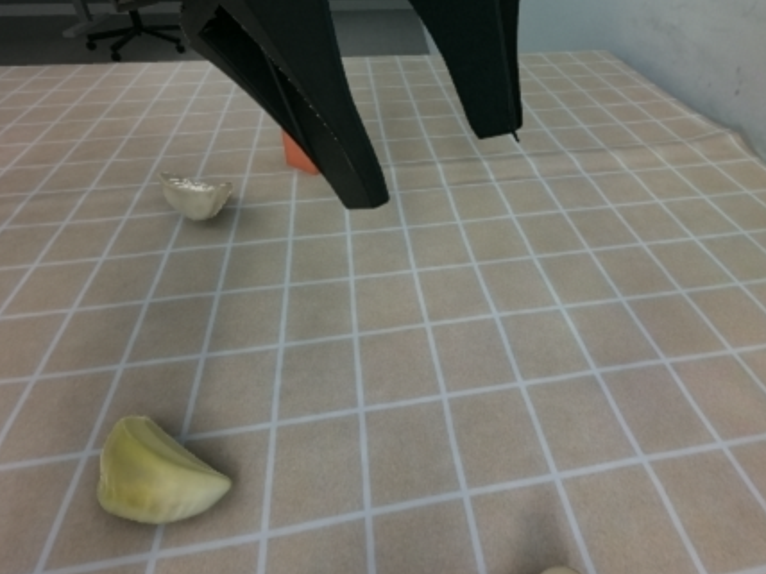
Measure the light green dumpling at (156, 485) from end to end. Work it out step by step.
Physical size ≈ 4.4 cm
Edge pixels: (103, 446), (195, 514)
Size in the image = √((195 − 103)² + (514 − 446)²) = 114 px
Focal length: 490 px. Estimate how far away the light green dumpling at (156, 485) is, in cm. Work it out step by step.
Distance from the camera = focal length × physical size / size in the image = 490 × 4.4 / 114 = 18.9 cm
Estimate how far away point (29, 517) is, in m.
0.191
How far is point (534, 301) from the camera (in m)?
0.290
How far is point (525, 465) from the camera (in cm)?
21.0
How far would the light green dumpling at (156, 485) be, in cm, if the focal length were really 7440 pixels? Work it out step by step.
Distance from the camera = focal length × physical size / size in the image = 7440 × 4.4 / 114 = 287.2 cm
